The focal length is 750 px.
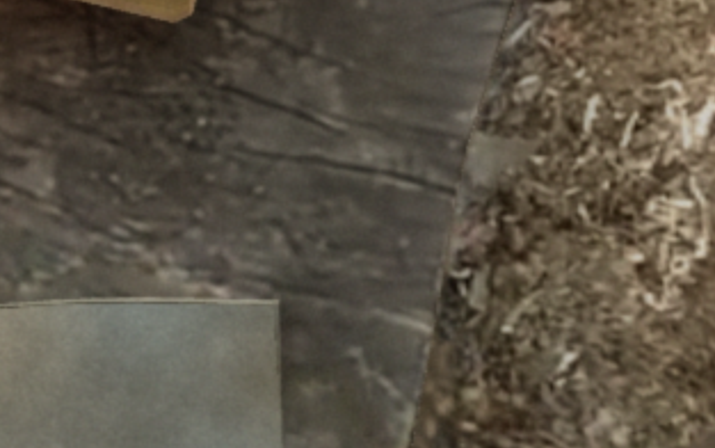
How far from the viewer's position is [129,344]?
16.9cm

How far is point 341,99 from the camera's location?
0.177 meters

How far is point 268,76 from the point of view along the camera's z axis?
17.6 cm

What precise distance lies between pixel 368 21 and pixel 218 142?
0.045 meters

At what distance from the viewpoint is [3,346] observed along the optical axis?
16.7 centimetres

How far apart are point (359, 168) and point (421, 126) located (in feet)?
0.057

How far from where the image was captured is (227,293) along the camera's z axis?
17.3 cm

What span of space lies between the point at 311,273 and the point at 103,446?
2.45 inches

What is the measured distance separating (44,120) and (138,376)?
0.210ft

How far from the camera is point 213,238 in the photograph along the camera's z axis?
173 mm

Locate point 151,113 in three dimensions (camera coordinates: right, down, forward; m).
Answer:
(-0.048, -0.026, 0.174)

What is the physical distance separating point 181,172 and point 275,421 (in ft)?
0.202

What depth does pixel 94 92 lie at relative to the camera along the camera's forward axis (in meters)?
0.173

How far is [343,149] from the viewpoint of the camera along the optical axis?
6.93 inches

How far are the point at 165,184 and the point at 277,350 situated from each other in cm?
4.7

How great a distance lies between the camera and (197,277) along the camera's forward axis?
17.2cm

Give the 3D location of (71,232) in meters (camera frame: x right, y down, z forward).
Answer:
(-0.067, 0.002, 0.171)

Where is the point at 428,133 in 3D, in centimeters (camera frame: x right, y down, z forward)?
(1.6, -2.1, 17.8)
